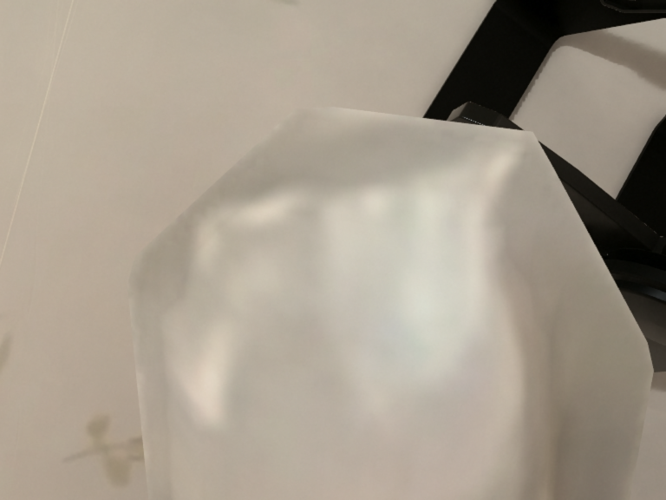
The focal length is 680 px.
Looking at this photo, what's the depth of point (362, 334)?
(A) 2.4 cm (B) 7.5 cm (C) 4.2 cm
(B)

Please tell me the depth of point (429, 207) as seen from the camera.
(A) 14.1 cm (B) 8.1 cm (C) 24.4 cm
(B)

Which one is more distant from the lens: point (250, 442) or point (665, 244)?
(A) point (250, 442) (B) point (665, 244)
(B)

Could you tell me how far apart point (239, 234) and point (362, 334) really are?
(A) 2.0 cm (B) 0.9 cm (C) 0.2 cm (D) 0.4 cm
(A)

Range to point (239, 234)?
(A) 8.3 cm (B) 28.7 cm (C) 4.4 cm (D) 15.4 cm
(A)

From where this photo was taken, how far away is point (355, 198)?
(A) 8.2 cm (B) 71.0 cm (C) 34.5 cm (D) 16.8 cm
(A)

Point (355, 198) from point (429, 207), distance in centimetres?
0.9 cm.

